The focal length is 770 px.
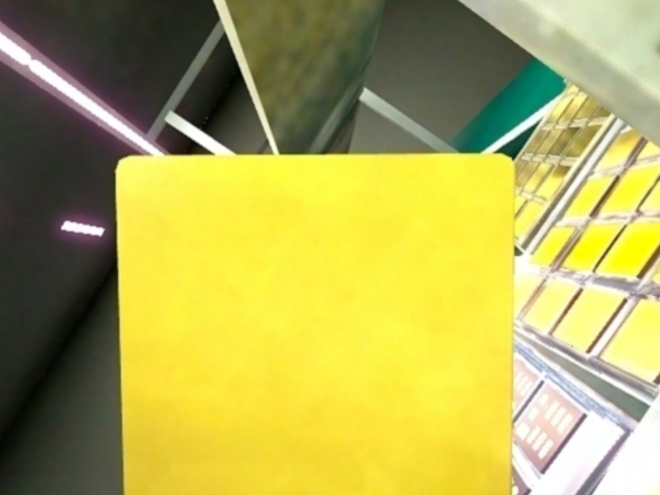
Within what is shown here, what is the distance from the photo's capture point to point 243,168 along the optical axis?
0.105 metres

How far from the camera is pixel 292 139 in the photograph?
6.157 ft

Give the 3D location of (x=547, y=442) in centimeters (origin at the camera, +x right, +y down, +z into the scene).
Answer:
(16.0, 14.4, 55.4)

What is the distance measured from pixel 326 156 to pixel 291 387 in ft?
0.104

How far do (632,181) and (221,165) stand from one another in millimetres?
767

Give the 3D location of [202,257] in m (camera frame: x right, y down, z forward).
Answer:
(-0.017, 0.002, 0.105)

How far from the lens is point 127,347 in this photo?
0.342 feet

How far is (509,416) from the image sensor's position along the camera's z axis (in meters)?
0.104

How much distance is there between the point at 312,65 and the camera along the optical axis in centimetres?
150.6

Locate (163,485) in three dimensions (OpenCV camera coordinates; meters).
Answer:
(-0.023, 0.033, 0.103)

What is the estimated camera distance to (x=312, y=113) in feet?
6.309

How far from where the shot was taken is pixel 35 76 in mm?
1703

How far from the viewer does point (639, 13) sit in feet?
1.207

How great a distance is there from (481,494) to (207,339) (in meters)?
0.043

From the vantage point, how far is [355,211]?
10.5 centimetres
